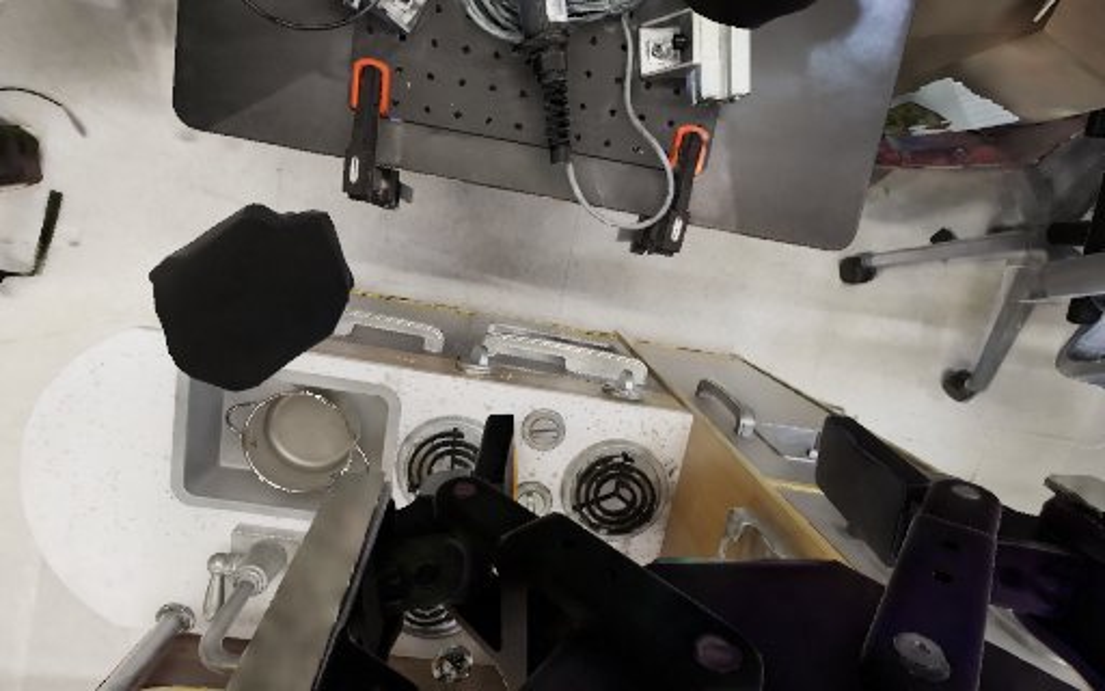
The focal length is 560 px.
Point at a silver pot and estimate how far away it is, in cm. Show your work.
Location: (283, 450)
Edges: (283, 390), (314, 492)
Span in pixels = √((314 − 283)² + (492 − 390)²) = 107 px
True span ≈ 13.3 cm
Distance = focal length × true span ÷ span in pixels = 560 × 13.3 ÷ 107 = 69.6 cm
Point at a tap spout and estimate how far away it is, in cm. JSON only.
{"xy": [238, 599], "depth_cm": 59.2}
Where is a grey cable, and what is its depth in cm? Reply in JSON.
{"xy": [594, 5], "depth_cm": 43.3}
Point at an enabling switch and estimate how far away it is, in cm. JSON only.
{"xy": [551, 16], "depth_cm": 41.5}
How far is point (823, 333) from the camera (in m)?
1.282
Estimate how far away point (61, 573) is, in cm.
68.4
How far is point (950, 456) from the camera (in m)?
1.369
